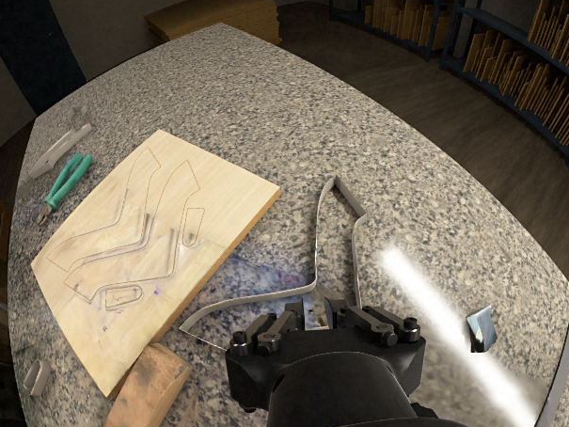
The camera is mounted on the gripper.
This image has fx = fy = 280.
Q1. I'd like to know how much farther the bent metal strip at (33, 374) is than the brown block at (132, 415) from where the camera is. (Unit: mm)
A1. approx. 30 mm

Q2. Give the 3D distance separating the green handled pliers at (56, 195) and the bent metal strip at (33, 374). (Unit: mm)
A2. approx. 311 mm

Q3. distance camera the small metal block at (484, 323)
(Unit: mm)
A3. approx. 218 mm

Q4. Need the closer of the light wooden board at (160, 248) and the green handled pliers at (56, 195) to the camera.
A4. the light wooden board

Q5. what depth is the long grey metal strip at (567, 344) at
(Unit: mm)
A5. approx. 190 mm

